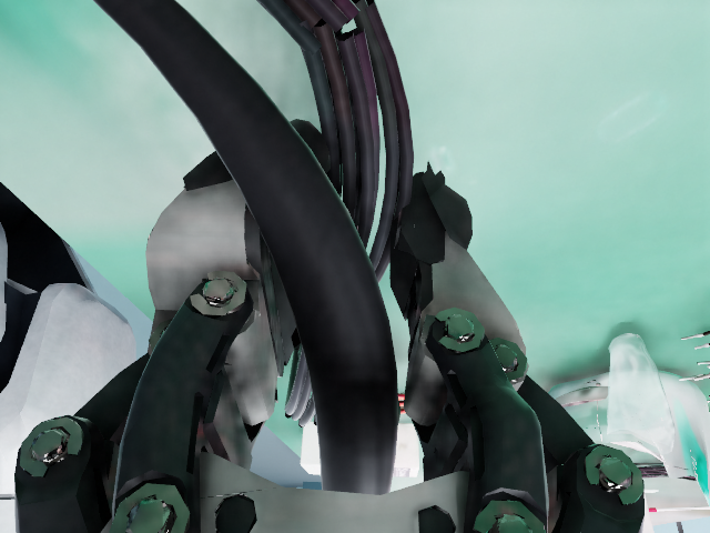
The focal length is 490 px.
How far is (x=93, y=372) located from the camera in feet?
1.541

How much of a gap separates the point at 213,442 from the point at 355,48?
67mm

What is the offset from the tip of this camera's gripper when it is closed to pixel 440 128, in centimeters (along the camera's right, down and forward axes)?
(4.0, -4.6, 10.5)

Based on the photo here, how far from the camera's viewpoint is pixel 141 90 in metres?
0.221

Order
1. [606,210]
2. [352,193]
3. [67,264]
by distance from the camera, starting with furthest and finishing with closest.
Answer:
[67,264] > [606,210] > [352,193]

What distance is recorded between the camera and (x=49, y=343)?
439 millimetres

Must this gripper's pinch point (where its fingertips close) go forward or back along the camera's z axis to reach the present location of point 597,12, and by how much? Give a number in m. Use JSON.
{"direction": "forward", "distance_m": 0.054}

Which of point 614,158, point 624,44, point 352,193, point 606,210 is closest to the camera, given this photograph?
point 352,193

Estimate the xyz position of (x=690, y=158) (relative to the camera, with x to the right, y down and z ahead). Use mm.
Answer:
(167, -54, 245)

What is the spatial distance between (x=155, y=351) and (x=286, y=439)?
0.842 m

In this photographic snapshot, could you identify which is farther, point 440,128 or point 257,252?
point 440,128

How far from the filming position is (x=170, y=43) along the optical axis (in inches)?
2.80

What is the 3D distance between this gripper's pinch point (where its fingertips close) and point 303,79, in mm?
106

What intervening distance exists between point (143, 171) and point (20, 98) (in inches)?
2.45

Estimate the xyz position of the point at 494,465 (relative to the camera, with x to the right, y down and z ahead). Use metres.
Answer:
(0.018, 0.026, 0.063)

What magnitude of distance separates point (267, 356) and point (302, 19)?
6.2 cm

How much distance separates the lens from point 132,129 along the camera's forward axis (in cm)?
24.2

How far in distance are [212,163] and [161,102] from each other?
0.163 m

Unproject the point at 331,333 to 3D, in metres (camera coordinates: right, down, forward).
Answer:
(-0.004, 0.012, 0.089)

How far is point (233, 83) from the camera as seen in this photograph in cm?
7.4

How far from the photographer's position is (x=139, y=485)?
2.39 inches

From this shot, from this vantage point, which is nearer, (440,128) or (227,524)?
(227,524)

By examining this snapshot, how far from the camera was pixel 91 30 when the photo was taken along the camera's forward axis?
19.6cm

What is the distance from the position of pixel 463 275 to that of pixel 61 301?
0.473 meters

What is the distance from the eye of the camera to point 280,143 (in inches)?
3.03

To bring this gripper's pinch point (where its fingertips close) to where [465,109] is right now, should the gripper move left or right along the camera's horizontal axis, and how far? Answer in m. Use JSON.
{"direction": "right", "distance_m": 0.049}

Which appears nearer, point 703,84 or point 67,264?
point 703,84
